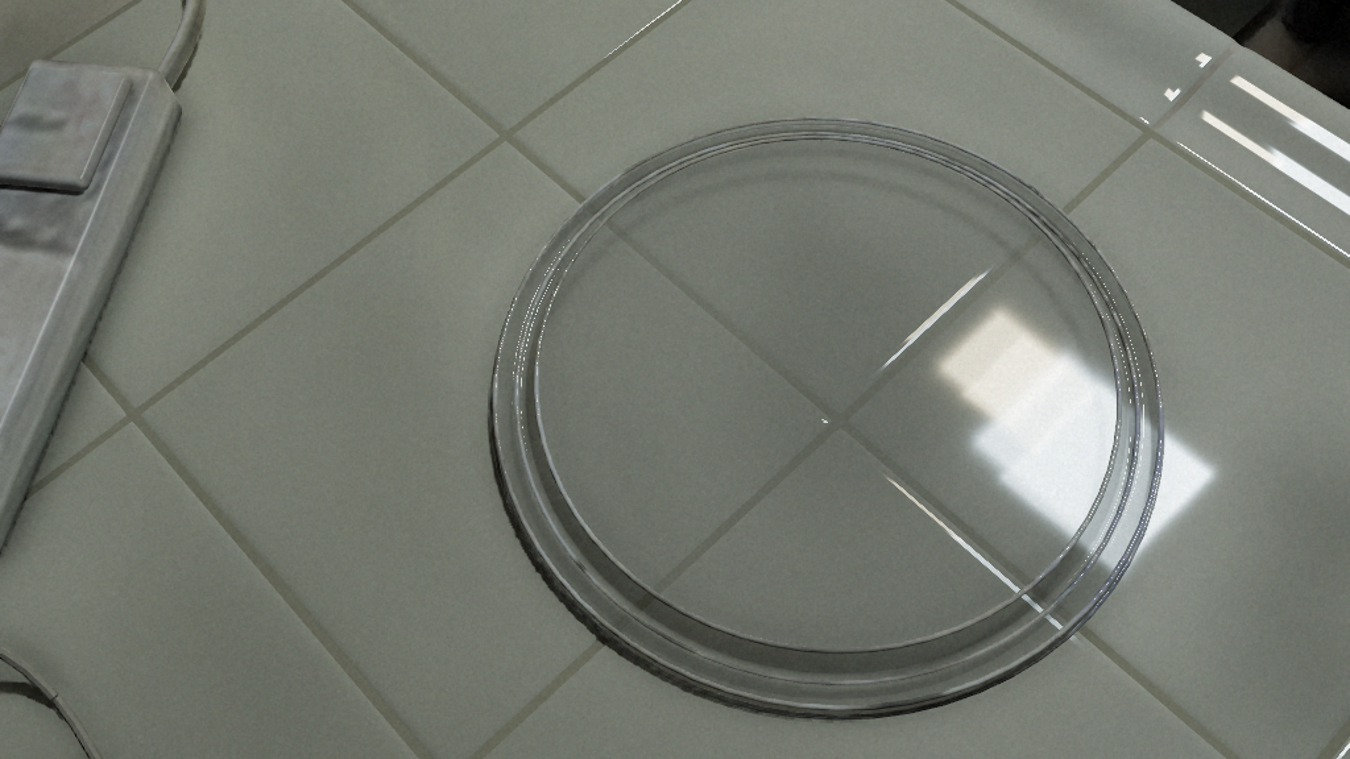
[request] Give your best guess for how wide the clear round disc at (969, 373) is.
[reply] 20.0 cm
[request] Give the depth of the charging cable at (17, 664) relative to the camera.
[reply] 34.3 cm
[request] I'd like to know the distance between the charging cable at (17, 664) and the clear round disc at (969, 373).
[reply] 28.0 cm
